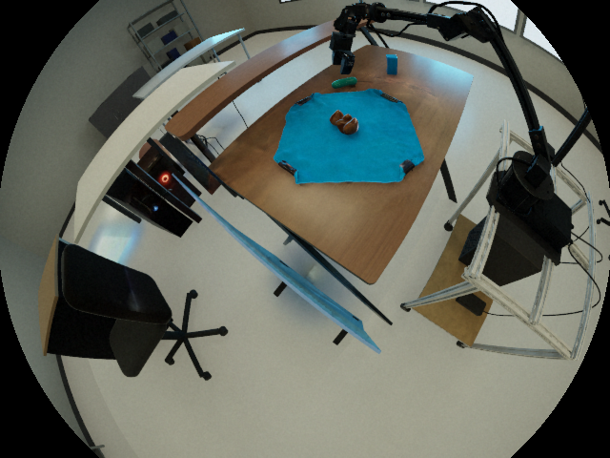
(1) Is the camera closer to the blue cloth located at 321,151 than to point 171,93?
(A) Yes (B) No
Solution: (A)
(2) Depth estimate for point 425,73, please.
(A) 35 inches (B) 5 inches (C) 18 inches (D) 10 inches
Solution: (C)
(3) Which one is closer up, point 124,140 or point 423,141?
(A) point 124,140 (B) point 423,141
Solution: (B)
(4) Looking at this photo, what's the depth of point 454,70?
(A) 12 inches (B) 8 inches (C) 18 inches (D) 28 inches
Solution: (C)
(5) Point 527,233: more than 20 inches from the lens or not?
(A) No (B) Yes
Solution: (A)
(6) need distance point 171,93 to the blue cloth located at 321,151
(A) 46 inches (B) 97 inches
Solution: (A)
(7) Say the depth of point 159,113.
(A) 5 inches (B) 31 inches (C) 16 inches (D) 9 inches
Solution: (B)
